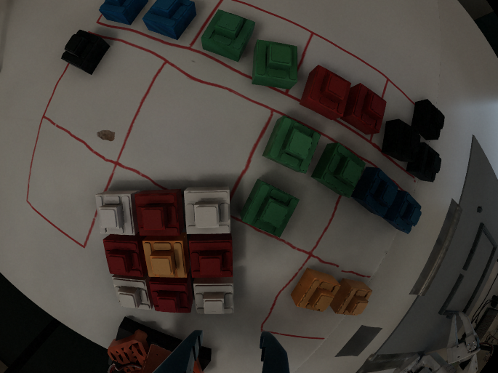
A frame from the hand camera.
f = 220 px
How far sideways must you move the gripper to be aligned with the green block at (277, 70)?
=> Looks like 1.5 in right.
How should I move — left/right, up/down — so the gripper aims at the black block at (407, 139)?
=> Slide 6.3 in right and 4.9 in up.
Is the red block at (332, 97) on the left or right of the gripper as seen in the photo?
=> Pretty sure it's right.
image from the wrist: is it up or down to get on the green block at (277, 70)
=> Move up in the image.
